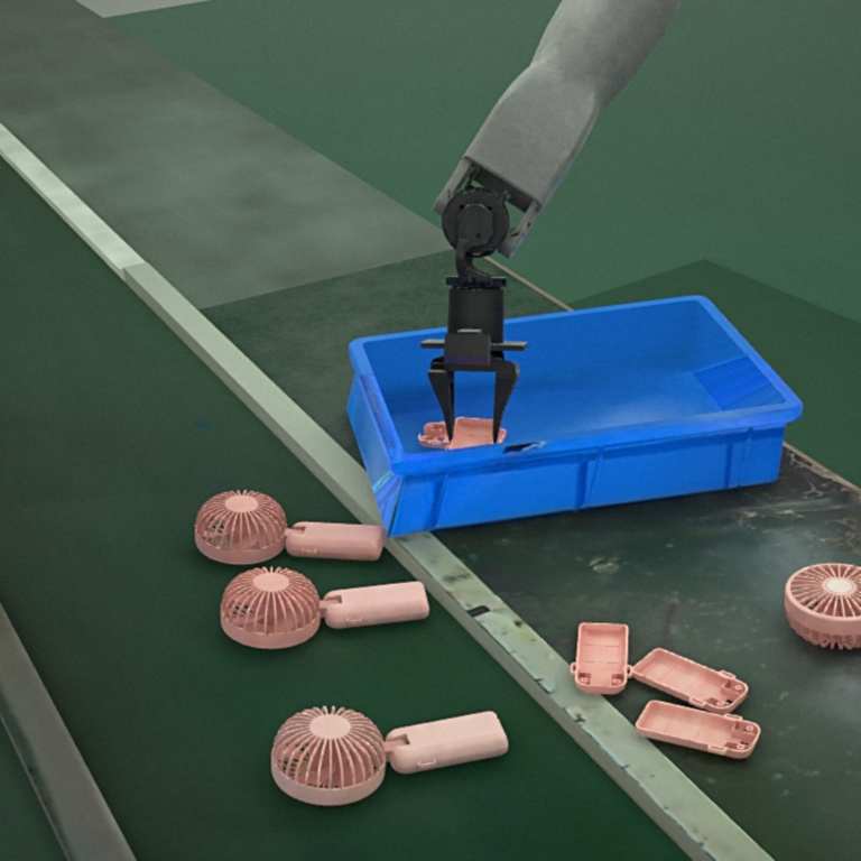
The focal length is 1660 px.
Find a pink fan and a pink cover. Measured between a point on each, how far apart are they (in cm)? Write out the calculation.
Pink fan: at (277, 616), depth: about 147.9 cm
Pink cover: at (599, 657), depth: about 140.9 cm
Gap in the image plane: about 28.2 cm
Depth gap = 147.9 - 140.9 = 7.0 cm
Total distance = sqrt(gap in the image plane^2 + depth gap^2) = sqrt(28.2^2 + 7.0^2) = 29.1 cm
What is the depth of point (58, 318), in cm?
217.1
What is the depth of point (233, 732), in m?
1.37
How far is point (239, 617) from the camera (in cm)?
145.9
